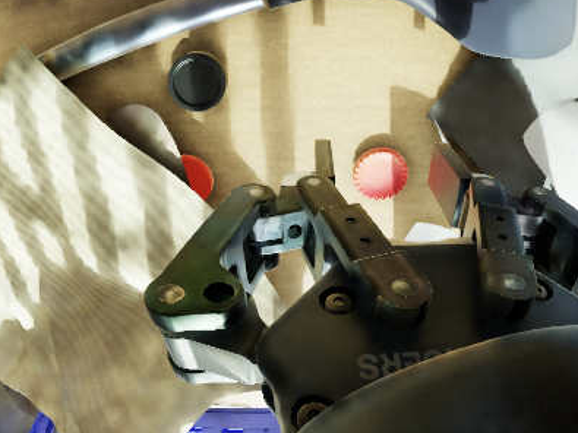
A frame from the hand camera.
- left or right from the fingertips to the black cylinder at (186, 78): left
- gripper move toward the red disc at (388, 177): right 1.3 cm, down 3.0 cm and forward 3.9 cm
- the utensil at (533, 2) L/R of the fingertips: right
